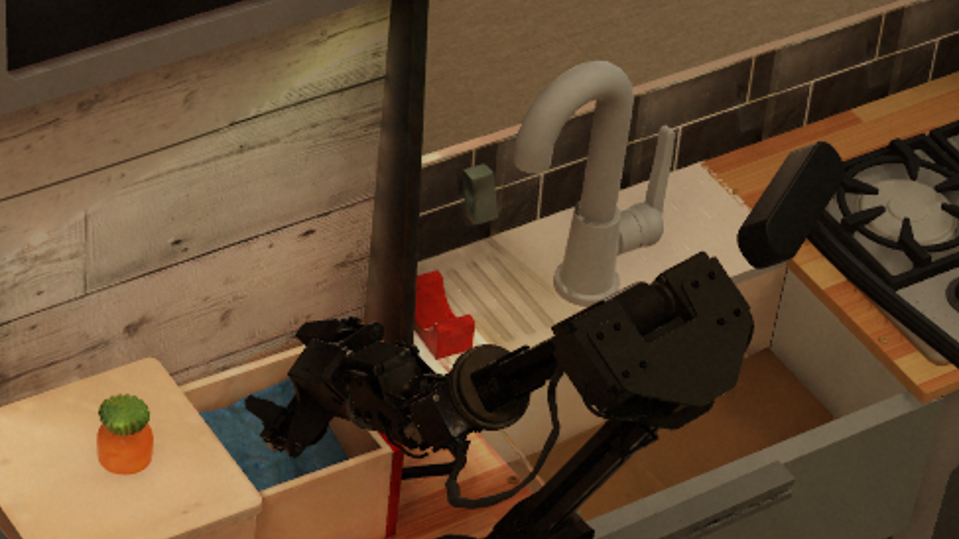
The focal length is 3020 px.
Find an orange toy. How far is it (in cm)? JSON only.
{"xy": [123, 453], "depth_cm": 192.5}
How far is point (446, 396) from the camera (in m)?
1.742
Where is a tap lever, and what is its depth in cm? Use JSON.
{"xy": [646, 213], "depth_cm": 223.7}
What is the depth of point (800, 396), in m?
2.332
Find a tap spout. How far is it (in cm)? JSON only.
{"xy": [613, 85], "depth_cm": 210.0}
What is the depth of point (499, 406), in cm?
172.5
